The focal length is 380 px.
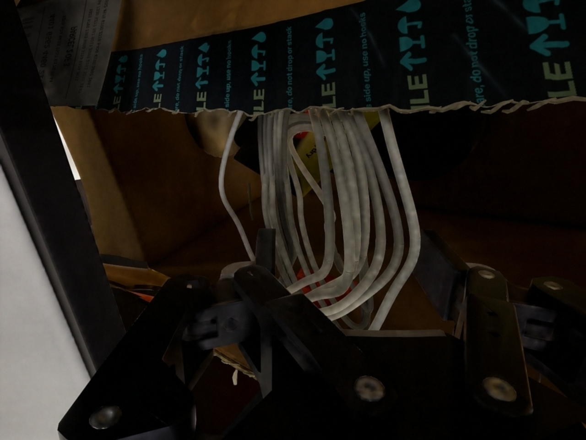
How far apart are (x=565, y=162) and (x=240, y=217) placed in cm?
33.7

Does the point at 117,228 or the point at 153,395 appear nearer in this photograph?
the point at 153,395

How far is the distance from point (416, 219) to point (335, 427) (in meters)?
0.066

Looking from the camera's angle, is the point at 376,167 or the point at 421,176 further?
the point at 421,176

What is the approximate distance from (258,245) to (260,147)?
8.0 centimetres

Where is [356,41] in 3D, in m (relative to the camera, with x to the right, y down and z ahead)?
(0.021, -0.058, 0.123)

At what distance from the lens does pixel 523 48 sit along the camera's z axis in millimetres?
93

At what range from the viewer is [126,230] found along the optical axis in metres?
0.395

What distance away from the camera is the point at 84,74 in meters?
0.215

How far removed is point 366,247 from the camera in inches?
4.52

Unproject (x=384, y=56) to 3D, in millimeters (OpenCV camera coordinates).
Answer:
(28, -50, 116)

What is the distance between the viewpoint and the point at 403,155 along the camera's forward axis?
29.0cm

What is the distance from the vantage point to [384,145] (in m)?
0.288

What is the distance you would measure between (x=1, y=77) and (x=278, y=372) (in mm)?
115

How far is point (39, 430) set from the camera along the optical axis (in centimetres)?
14.7

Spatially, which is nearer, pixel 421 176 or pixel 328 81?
pixel 328 81

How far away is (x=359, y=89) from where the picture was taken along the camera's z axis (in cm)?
11.9

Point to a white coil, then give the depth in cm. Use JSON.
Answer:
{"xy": [356, 191], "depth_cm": 11.3}
